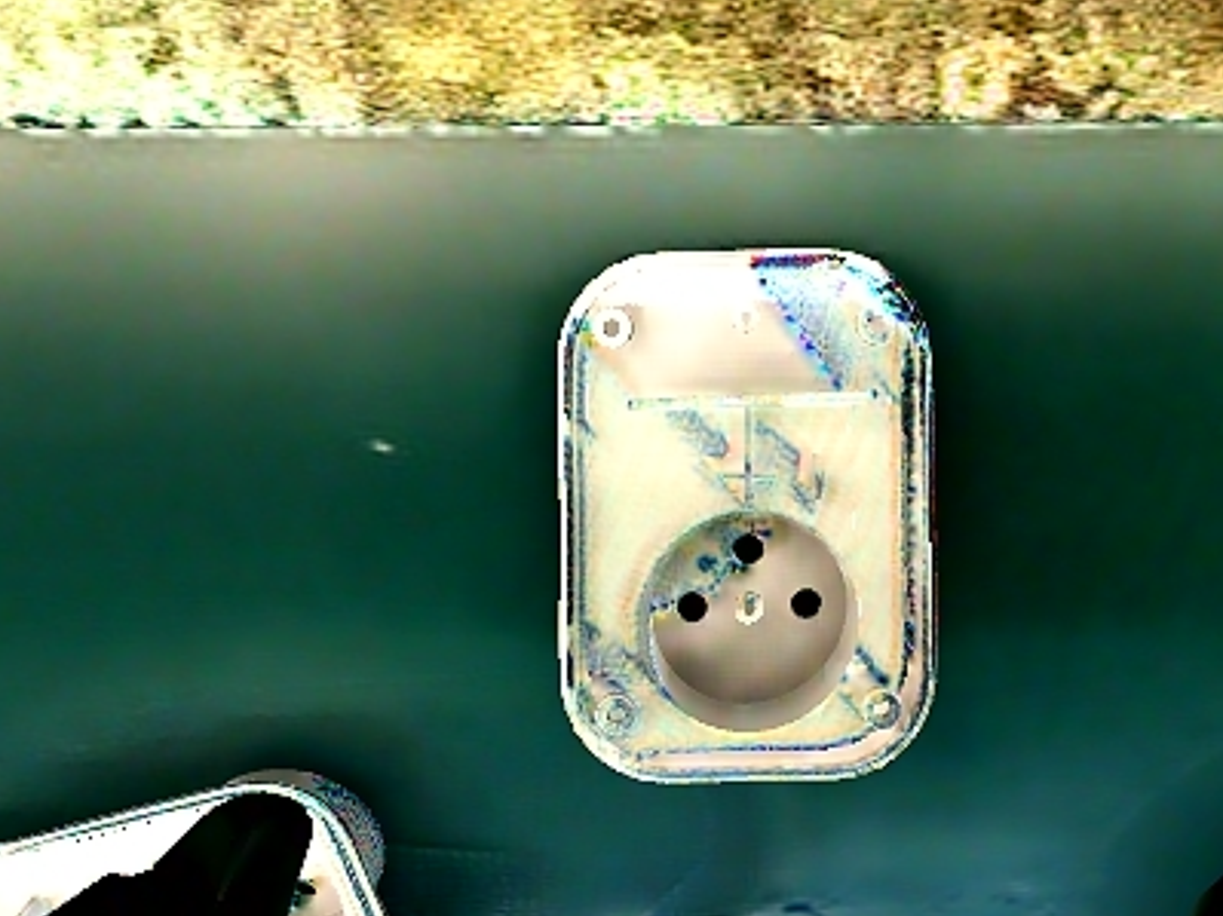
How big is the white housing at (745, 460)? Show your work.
Real span ≈ 8.1 cm
Edges: (742, 251), (751, 780)
Span in the image = √((751 - 742)² + (780 - 251)²) = 529 px
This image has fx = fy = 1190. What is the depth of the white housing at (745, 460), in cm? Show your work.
Depth = focal length · real span / span in the image = 1190 · 8.1 / 529 = 18.2 cm
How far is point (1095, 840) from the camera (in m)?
0.234
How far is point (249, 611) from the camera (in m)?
0.210
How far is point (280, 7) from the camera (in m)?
0.165
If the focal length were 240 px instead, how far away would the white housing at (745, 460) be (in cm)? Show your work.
Depth = focal length · real span / span in the image = 240 · 8.1 / 529 = 3.7 cm
